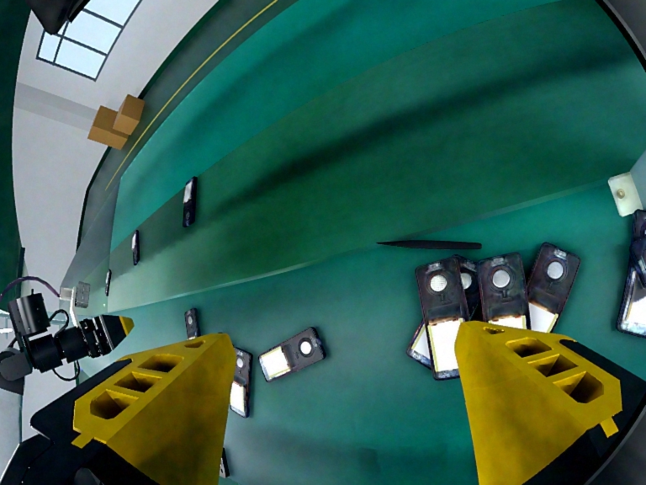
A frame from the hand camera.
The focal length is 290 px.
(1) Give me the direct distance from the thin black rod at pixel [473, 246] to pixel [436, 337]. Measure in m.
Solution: Approx. 0.100 m.
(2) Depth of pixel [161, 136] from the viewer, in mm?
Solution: Approx. 908 mm.
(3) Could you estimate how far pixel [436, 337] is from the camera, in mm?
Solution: Approx. 255 mm.
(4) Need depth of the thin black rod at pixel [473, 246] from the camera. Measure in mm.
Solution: Approx. 271 mm.
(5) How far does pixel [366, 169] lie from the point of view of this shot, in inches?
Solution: Approx. 14.5 in.
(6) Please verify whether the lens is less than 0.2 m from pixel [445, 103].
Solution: No.
